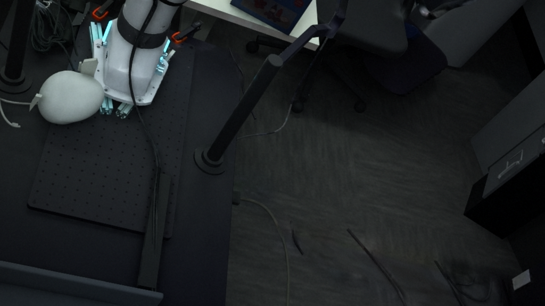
Operator: Determine whether the point at [444, 200] is positioned at a distance of less than 7 m from the camera. Return a boolean.
Robot: true
Operator: distance from camera to the point at [111, 112]?
Robot: 1.47 m
Operator: What's the distance to the point at [213, 289] from the camera position?
Robot: 1.35 m
